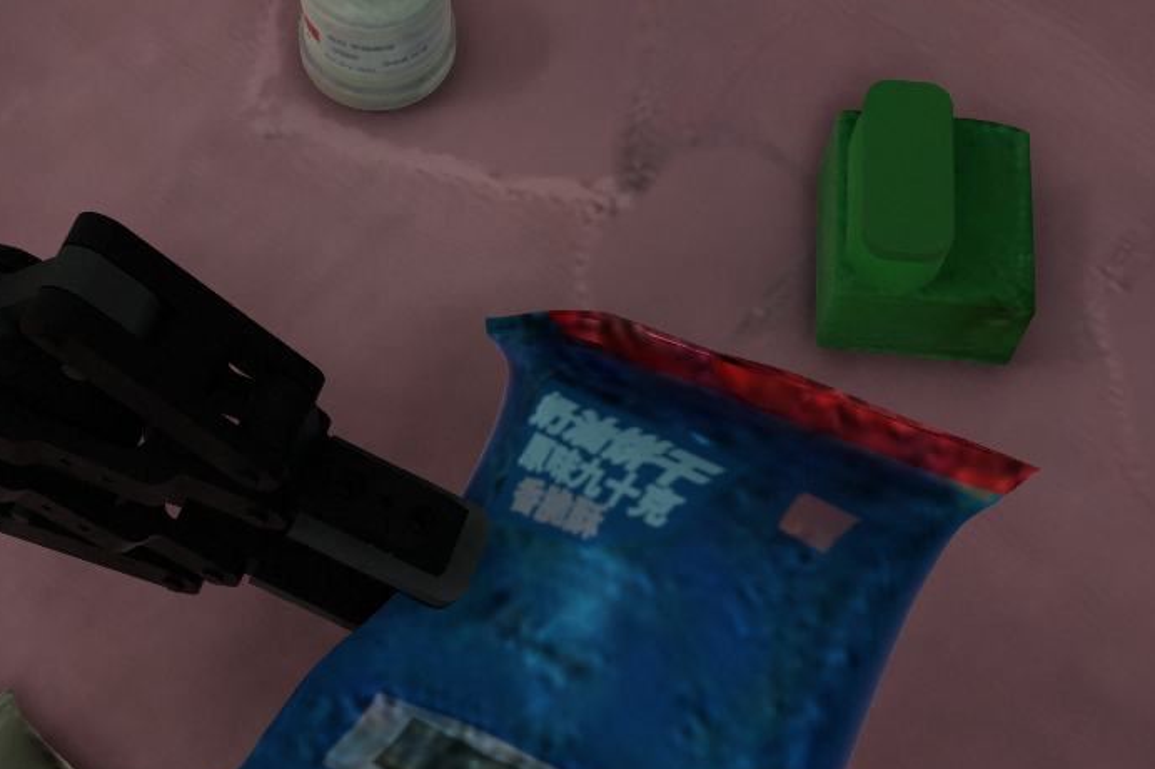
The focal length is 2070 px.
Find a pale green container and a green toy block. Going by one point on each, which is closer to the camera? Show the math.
Pale green container: at (339, 60), depth ≈ 67.7 cm
Green toy block: at (890, 256), depth ≈ 60.2 cm
Compare the depths: 60.2 < 67.7
Closer: green toy block
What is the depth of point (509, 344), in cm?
46.1
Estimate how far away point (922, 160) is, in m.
0.612
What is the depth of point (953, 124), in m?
0.644
